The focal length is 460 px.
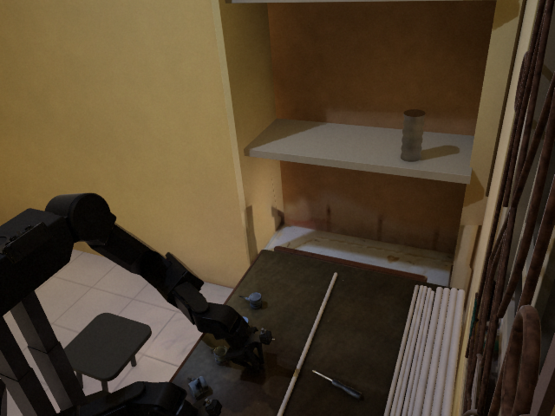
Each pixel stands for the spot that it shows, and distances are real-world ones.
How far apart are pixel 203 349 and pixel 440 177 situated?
2.995 ft

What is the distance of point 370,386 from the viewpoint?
47.64 inches

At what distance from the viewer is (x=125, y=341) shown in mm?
2097

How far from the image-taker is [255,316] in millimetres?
1451

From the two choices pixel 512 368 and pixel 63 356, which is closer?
pixel 512 368

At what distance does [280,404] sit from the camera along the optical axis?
1.185 m

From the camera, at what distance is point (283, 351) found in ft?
4.356

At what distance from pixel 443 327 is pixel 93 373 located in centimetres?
144.4

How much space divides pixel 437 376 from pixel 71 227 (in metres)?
0.986

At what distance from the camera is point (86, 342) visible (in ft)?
6.905

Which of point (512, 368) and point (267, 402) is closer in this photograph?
point (512, 368)

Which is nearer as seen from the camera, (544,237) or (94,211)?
(544,237)

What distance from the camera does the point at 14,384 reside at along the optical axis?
1.187 meters

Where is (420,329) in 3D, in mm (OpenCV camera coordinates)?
(413, 353, 1342)

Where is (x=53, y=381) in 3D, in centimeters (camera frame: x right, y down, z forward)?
(-63.9, 49.6, 132.2)

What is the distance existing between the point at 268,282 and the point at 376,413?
22.80 inches

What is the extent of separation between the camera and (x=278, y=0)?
1.407m
